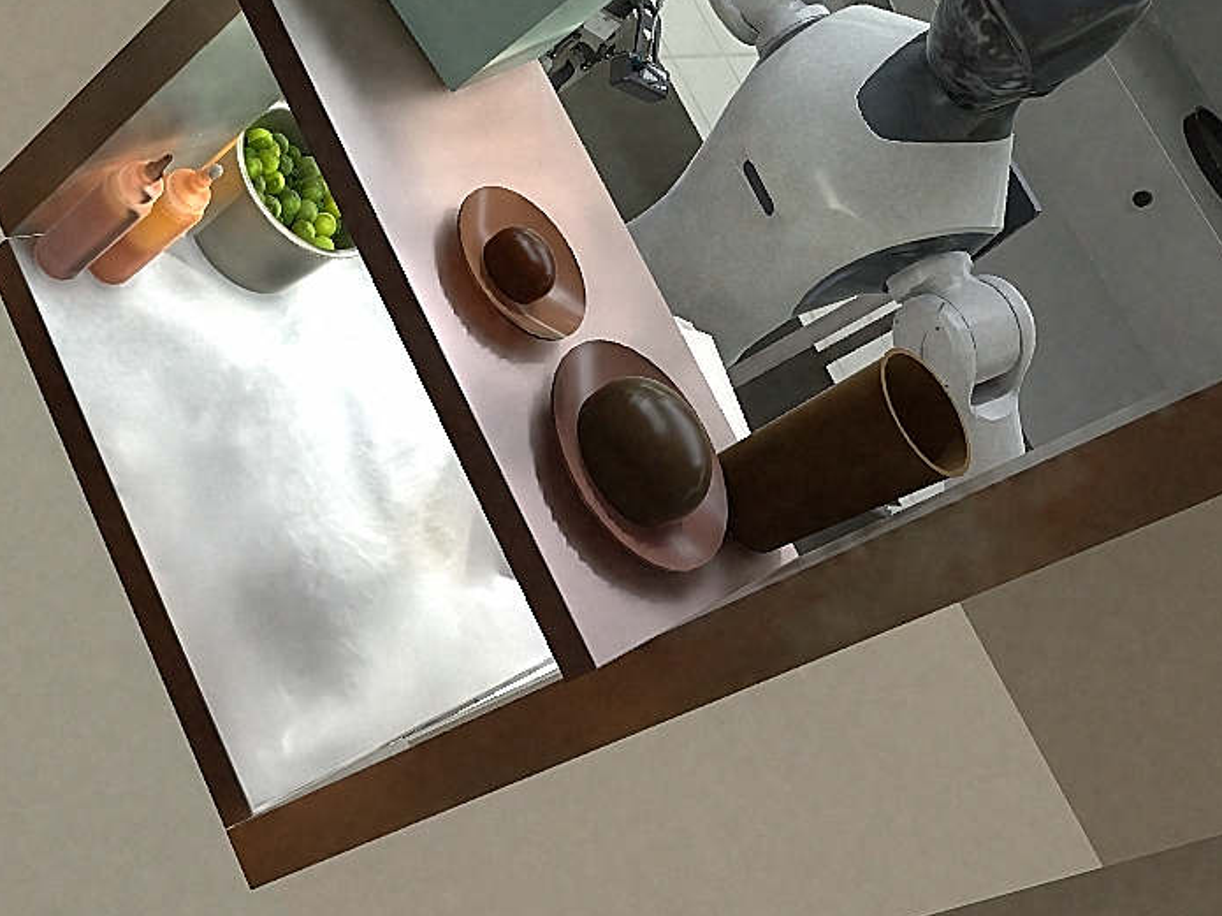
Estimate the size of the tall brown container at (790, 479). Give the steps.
Actual size ≈ 16.9 cm
Edge pixels: (726, 491), (954, 401)
Size in pixels = √((954 - 726)² + (491 - 401)²) = 245 px
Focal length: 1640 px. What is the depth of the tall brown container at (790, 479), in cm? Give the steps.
Distance from the camera = focal length · actual size / size in pixels = 1640 · 16.9 / 245 = 113.1 cm
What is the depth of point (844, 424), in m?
1.097
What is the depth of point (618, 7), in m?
1.749
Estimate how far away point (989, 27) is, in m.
1.645
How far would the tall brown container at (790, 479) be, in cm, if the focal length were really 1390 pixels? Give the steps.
Distance from the camera = focal length · actual size / size in pixels = 1390 · 16.9 / 245 = 95.9 cm
